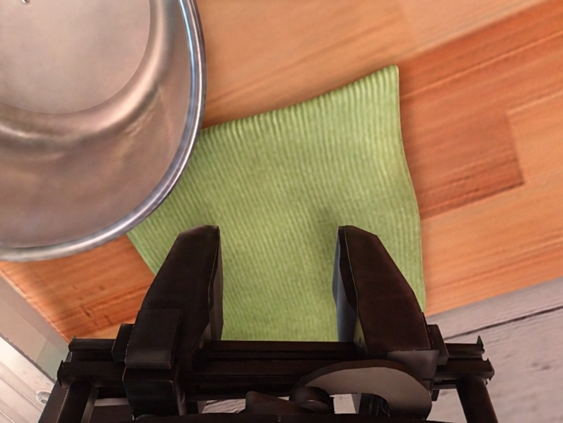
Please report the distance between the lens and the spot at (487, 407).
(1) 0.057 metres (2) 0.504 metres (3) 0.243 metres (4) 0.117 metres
4
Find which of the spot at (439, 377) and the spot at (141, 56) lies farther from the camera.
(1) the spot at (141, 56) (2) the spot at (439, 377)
1
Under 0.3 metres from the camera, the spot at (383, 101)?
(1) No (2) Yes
2
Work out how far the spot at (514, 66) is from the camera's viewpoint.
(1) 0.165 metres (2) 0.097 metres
1
